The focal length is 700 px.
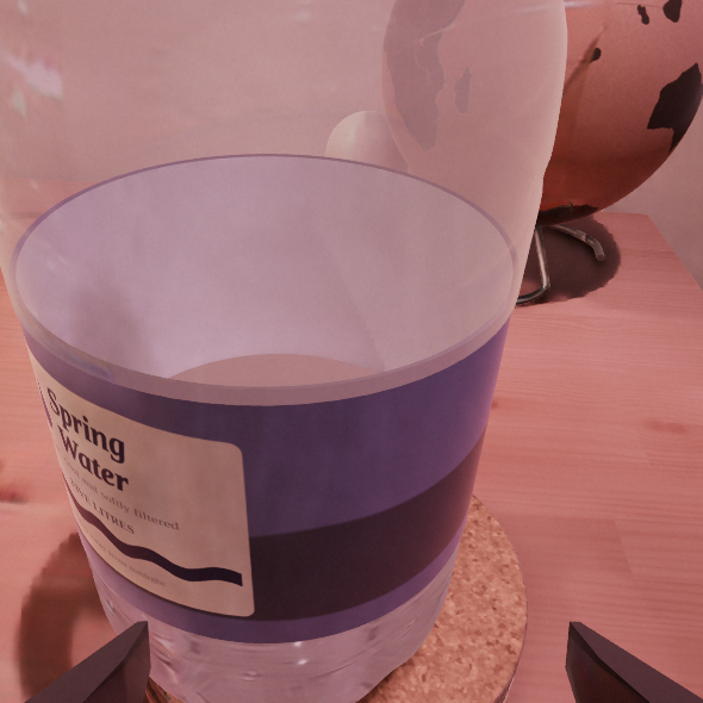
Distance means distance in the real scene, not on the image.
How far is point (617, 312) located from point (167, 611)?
483mm

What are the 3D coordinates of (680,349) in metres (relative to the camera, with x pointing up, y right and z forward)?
(0.001, 0.253, 0.546)

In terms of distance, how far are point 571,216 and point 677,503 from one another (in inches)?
9.29

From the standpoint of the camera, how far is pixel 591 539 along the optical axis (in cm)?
38.6

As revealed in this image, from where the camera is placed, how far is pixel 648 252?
0.684 meters

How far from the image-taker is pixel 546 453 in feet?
1.448

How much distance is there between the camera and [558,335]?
55.4 centimetres

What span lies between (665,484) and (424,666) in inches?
8.58

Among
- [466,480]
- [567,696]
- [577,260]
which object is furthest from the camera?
[577,260]

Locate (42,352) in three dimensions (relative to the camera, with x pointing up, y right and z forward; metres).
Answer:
(0.000, -0.077, 0.172)

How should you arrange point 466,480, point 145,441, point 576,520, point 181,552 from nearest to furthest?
1. point 145,441
2. point 181,552
3. point 466,480
4. point 576,520

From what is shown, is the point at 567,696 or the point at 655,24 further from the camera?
the point at 655,24

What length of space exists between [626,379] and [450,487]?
0.349m

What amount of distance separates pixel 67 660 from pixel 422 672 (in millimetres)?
161

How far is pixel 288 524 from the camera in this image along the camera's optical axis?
0.177m

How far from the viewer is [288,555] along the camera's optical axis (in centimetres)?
18.4

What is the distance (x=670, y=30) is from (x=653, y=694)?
1.509 feet

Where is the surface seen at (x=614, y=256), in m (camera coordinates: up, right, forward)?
(0.089, 0.248, 0.672)

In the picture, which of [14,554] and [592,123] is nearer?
[14,554]

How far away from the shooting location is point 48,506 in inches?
15.09

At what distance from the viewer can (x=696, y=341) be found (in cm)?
55.7

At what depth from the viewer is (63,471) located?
208mm

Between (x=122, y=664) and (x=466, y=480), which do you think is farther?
(x=466, y=480)
